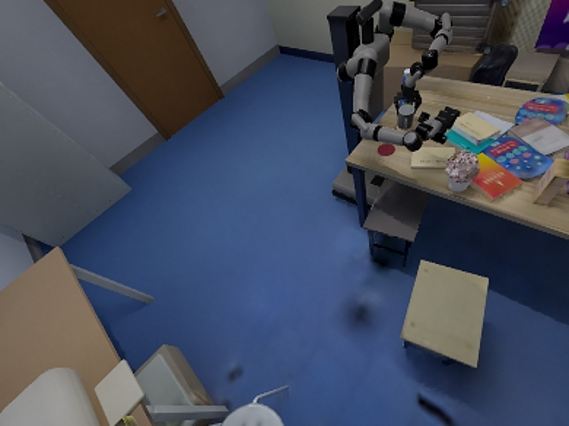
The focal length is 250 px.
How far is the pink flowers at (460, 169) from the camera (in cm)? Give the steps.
Physical size ≈ 12.8 cm
Edges: (449, 158), (471, 180)
Apparent size = √((471 − 449)² + (180 − 158)²) = 31 px
Depth = focal length × physical size / apparent size = 250 × 12.8 / 31 = 103.2 cm
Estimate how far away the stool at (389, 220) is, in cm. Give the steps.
Physical size ≈ 28.8 cm
Edges: (369, 213), (417, 230)
Apparent size = √((417 − 369)² + (230 − 213)²) = 51 px
Depth = focal length × physical size / apparent size = 250 × 28.8 / 51 = 141.2 cm
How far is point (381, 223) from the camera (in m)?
1.476
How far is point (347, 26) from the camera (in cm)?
119.0
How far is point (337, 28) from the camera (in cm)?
121.4
